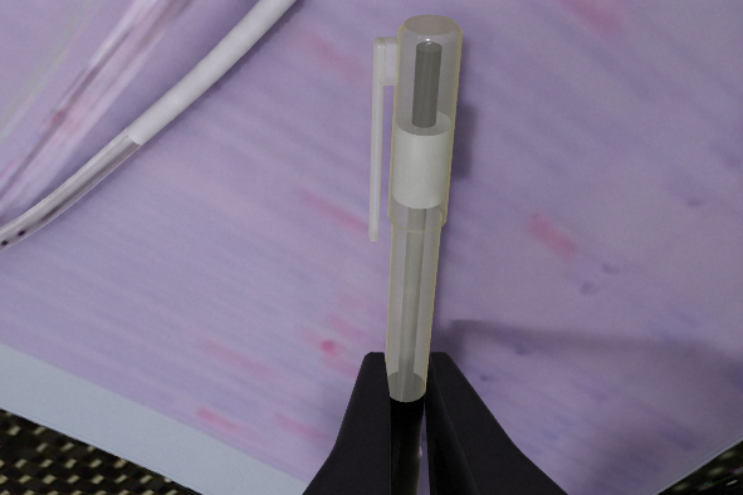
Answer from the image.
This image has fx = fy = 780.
- Is the white cable left or right of the gripper, and by how much? Answer in centimeters. Round it. Just the number. Positive means right.
= -3
- How far must you still advance to be level with the white cable? Answer in centimeters. Round it. Just the number.
= 1
